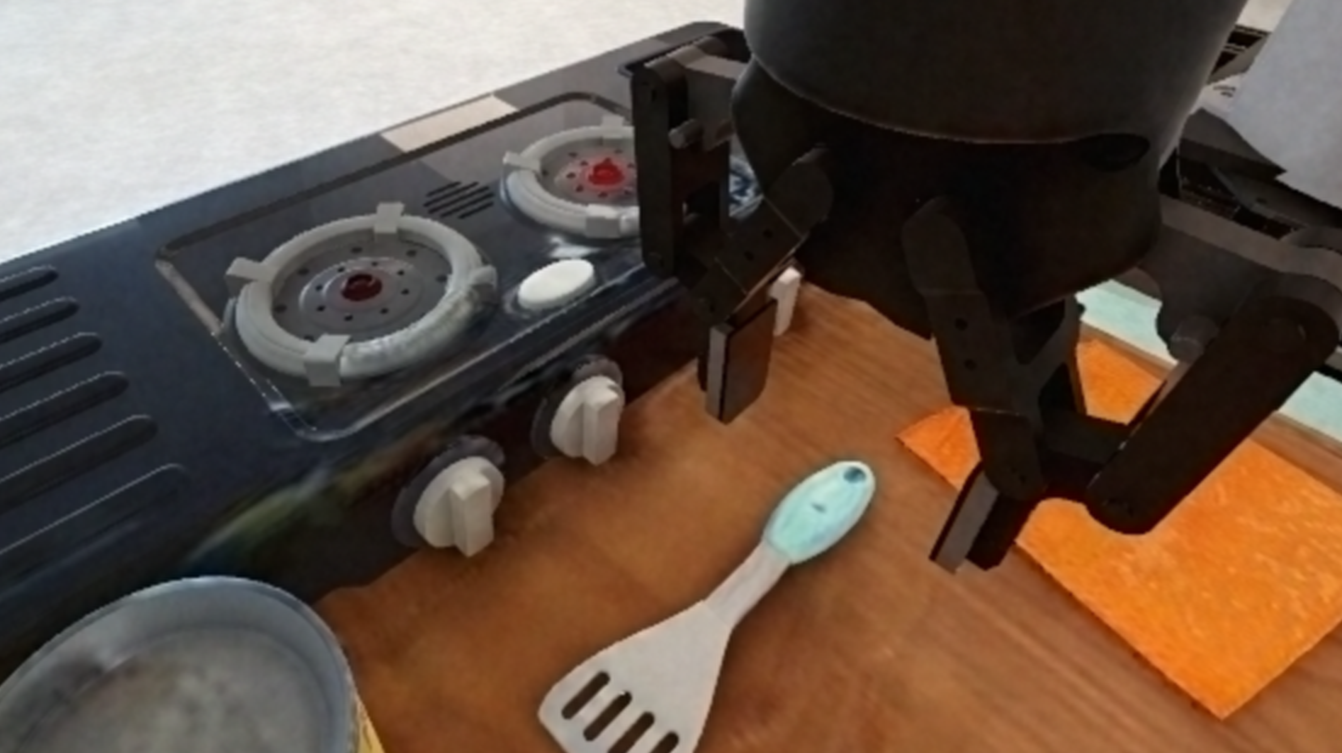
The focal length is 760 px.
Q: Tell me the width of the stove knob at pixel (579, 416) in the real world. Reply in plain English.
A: Maybe 0.8 inches.
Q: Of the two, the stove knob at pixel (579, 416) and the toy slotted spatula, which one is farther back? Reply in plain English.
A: Farther: the stove knob
